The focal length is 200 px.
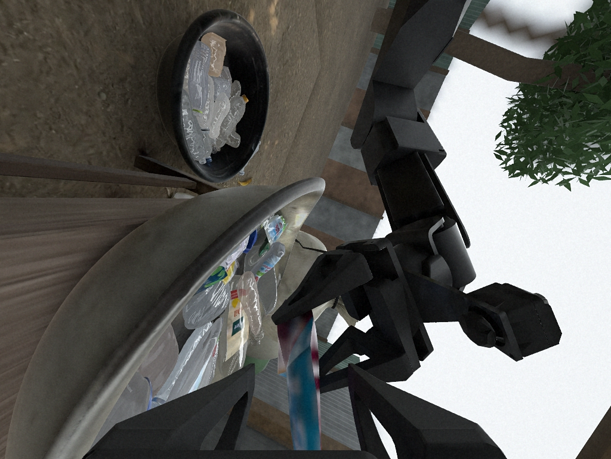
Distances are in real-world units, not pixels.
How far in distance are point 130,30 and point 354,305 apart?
2.849 ft

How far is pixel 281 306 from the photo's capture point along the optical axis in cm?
16.0

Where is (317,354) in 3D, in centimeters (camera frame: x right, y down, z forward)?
(0.7, 7.7, 12.5)

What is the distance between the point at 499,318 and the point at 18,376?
14.19 inches

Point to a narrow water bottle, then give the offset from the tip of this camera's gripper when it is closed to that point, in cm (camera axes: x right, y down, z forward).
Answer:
(270,255), offset (-8.4, -2.2, 37.9)

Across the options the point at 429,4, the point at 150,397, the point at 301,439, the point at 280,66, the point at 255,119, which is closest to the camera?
the point at 301,439

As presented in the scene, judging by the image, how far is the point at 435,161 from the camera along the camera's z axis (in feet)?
1.073

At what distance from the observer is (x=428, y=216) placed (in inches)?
10.81

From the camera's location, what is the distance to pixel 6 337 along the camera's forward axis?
0.158m

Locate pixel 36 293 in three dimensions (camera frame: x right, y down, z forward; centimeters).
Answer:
(-21.9, 5.2, 16.5)

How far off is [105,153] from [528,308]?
90.0 centimetres

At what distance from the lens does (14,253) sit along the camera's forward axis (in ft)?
0.472

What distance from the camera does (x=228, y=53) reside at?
81.1 cm

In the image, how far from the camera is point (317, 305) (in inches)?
5.69

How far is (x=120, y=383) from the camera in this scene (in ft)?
0.340

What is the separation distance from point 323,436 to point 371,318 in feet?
4.875

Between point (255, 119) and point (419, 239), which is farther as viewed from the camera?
point (255, 119)

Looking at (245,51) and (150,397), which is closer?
(150,397)
